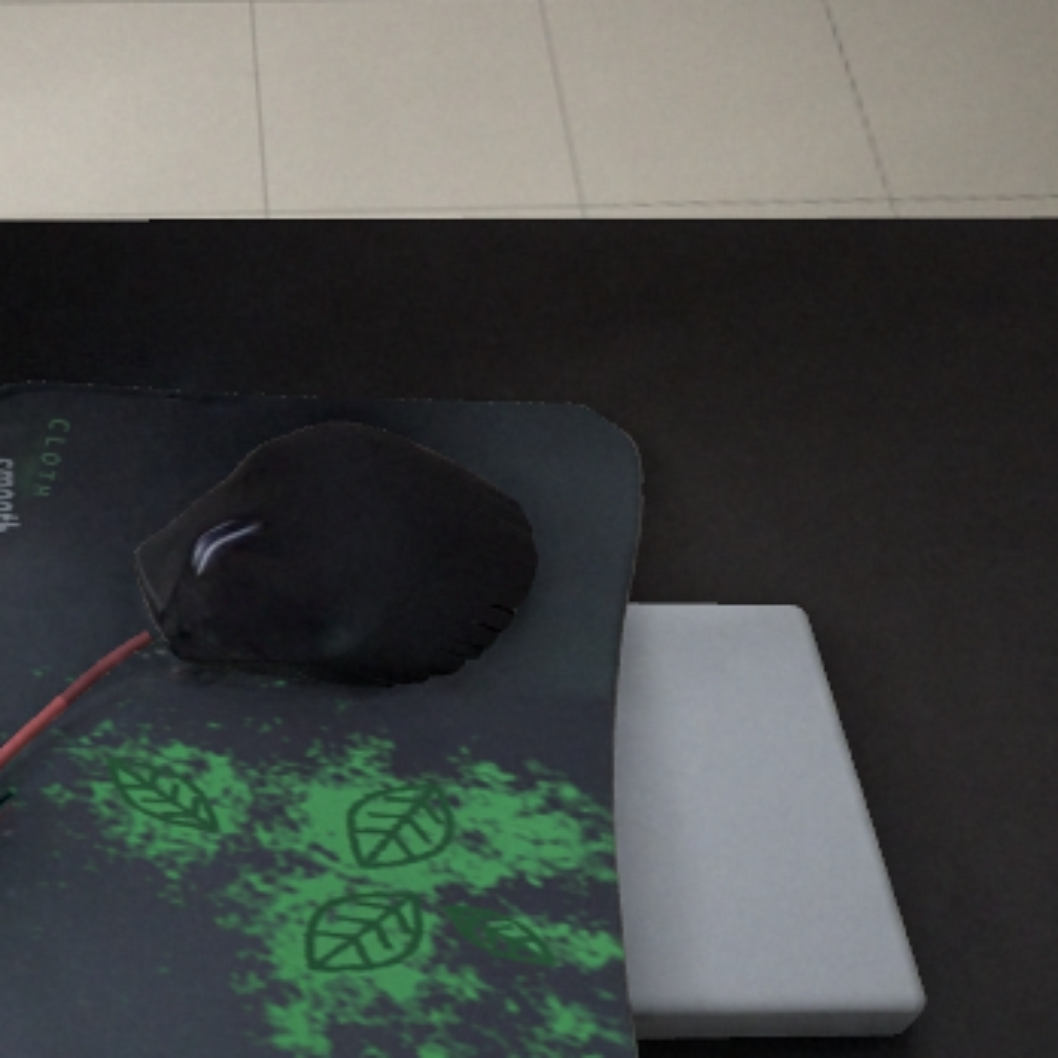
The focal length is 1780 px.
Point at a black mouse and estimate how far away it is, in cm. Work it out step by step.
Pixel: (366, 603)
Opposite edges: (161, 530), (534, 578)
Span in pixels = √((534 - 161)² + (578 - 530)²) = 376 px
Actual span ≈ 10.8 cm
Depth = focal length × actual span / span in pixels = 1780 × 10.8 / 376 = 51.1 cm
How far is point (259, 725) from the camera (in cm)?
47.4
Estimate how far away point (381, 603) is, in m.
0.474
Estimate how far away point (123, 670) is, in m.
0.483
